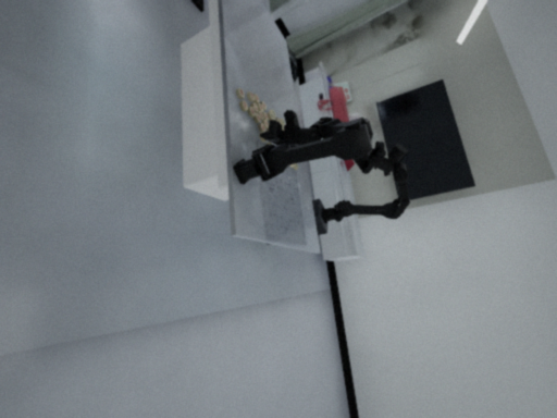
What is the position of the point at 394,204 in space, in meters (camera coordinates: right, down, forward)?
(0.597, -0.025, 1.427)

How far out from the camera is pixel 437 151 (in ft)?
7.617

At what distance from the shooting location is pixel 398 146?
3.880 feet

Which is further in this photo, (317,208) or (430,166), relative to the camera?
(430,166)

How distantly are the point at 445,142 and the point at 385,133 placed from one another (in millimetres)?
502

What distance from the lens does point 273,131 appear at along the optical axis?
872 millimetres

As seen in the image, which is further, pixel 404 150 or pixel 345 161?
pixel 345 161

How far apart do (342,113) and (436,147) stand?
2.952 ft

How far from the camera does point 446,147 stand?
229.5 centimetres

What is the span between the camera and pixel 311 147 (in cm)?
70.1

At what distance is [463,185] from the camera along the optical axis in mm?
2171

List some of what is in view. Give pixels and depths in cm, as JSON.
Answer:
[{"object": "translucent chess mat", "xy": [287, 222], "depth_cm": 107.9}, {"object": "red gift bag", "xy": [337, 106], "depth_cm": 270.1}]

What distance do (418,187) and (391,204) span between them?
1094mm

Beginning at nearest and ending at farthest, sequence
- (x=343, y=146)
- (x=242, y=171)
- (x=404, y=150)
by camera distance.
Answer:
(x=343, y=146) → (x=242, y=171) → (x=404, y=150)

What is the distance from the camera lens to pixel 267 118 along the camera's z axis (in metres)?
1.094

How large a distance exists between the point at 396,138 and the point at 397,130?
85 mm

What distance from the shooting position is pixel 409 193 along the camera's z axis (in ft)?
7.748

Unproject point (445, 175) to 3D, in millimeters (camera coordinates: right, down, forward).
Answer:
(1359, -270, 2252)
